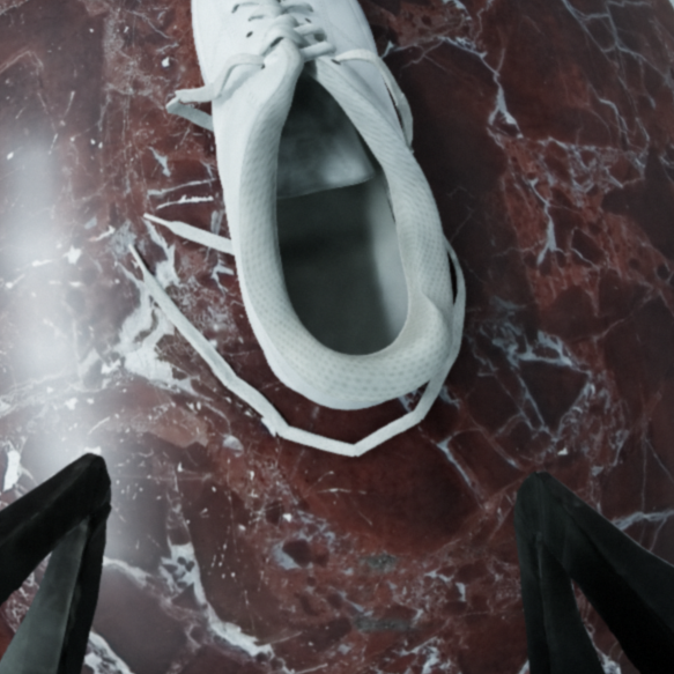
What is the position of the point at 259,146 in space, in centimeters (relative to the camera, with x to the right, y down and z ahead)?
(-2.4, -5.9, 14.4)

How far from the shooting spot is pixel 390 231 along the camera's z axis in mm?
215

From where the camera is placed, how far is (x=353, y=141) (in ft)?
0.61

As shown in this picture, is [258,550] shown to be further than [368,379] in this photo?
Yes

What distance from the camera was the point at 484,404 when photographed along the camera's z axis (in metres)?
0.26

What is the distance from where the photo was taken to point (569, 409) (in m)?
0.26

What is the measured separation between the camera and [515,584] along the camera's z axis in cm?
26.0

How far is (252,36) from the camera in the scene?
0.539ft

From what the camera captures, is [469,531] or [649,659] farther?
[469,531]

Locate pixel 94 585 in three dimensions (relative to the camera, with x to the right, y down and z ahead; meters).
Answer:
(-0.051, 0.057, 0.090)

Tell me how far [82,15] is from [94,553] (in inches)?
12.60

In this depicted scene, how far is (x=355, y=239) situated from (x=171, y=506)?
0.17 meters

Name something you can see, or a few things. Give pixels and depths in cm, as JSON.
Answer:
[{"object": "white shoelace", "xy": [170, 310], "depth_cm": 24.4}, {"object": "white shoe", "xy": [324, 180], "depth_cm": 18.3}]

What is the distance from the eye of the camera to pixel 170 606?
24.4 centimetres

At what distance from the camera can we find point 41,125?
0.795ft

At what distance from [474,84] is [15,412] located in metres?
0.34

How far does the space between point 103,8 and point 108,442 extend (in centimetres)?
27.3
